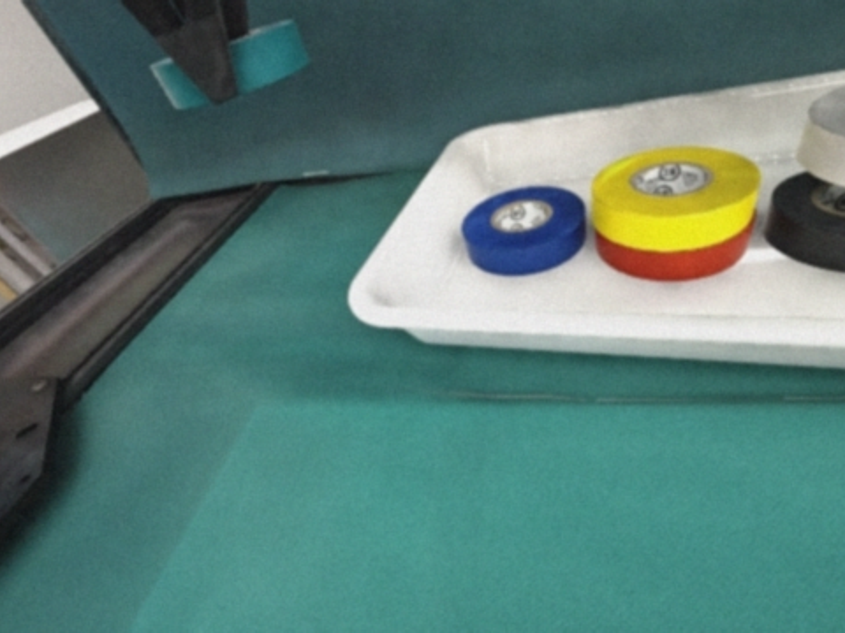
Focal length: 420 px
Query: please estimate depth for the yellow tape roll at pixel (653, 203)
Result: 19.9 centimeters
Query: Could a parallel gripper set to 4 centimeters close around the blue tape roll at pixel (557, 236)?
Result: no
